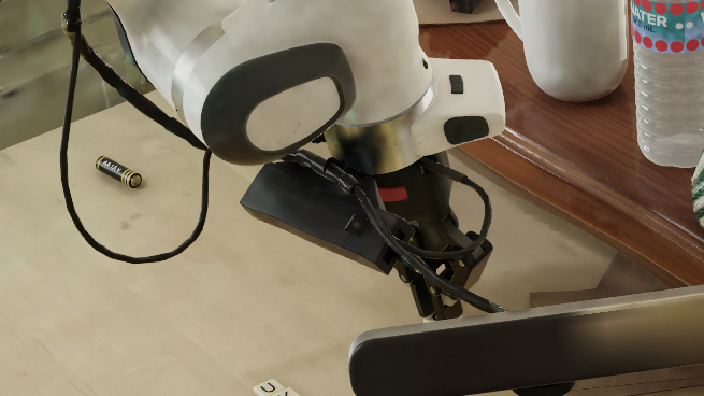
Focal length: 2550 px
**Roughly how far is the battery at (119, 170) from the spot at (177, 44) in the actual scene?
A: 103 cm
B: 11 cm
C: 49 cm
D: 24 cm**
C

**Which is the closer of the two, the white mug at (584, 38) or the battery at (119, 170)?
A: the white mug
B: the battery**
A

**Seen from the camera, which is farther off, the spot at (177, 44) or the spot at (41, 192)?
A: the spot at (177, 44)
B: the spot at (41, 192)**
B

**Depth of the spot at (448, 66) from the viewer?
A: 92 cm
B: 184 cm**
B

